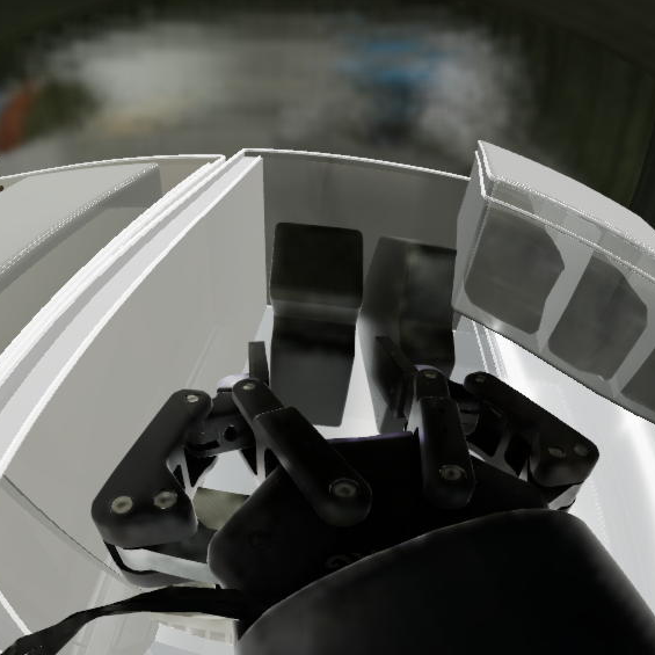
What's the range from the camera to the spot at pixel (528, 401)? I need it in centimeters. 11.6 cm from the camera.
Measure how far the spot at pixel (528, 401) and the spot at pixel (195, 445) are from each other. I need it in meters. Somewhere around 0.114 m.
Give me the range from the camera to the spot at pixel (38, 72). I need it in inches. I'd say 8.1 in.
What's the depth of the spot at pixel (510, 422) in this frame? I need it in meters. 0.115 m or so.
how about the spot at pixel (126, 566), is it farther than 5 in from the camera No.
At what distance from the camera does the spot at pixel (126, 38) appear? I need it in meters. 0.195 m from the camera.
